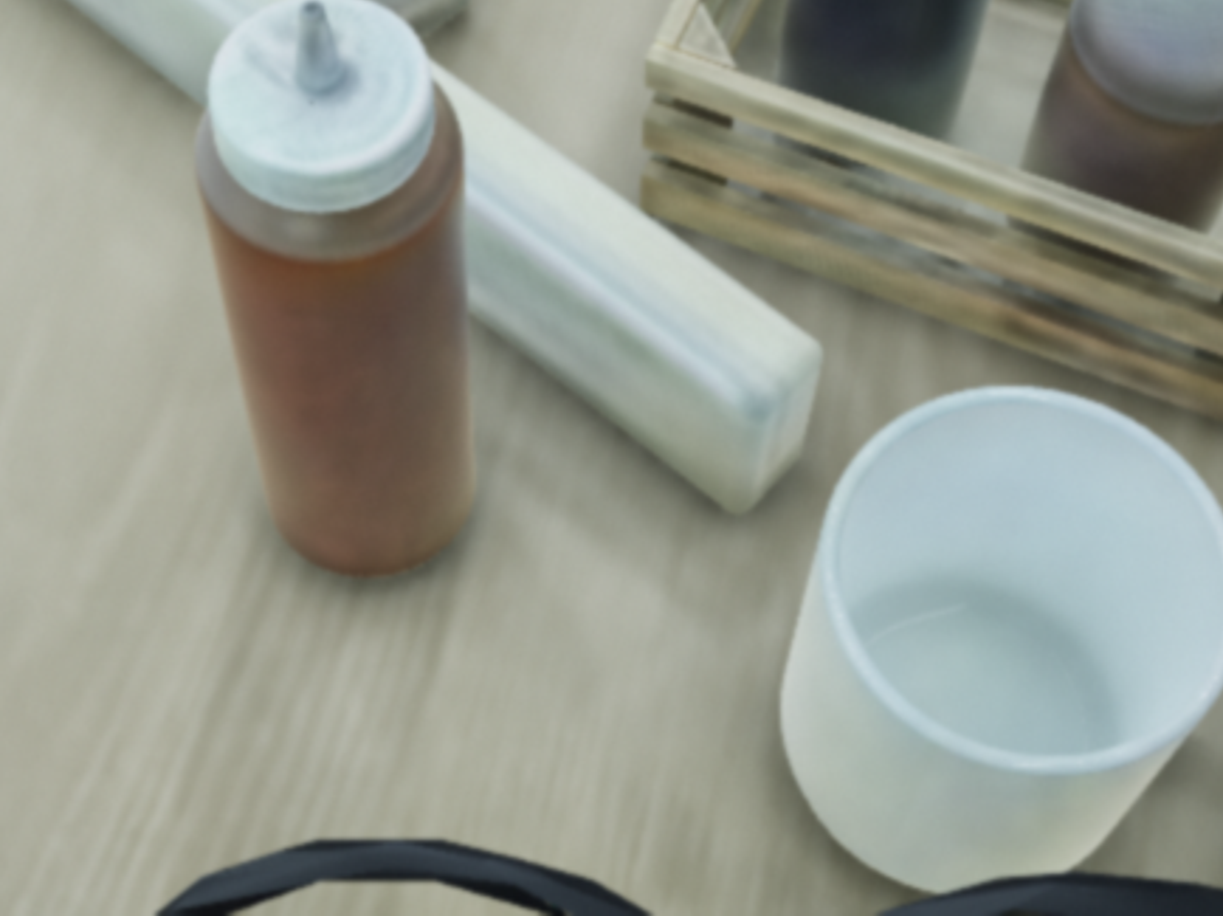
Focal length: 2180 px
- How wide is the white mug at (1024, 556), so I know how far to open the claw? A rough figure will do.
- 10 centimeters
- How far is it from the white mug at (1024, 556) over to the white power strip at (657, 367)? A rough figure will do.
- 9 centimeters
